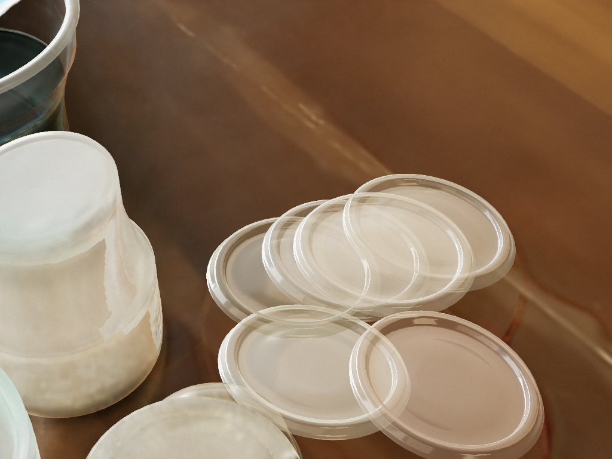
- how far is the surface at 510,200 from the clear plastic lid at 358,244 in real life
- 7.9 cm
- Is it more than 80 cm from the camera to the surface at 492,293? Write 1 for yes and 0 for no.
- 0
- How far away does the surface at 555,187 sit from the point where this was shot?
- 50.2 cm
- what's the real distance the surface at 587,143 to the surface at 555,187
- 3.3 cm
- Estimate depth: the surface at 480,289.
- 46.3 cm
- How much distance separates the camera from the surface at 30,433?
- 30.8 cm
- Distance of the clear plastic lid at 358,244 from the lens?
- 45.6 cm
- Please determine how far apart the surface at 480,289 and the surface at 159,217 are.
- 13.5 cm
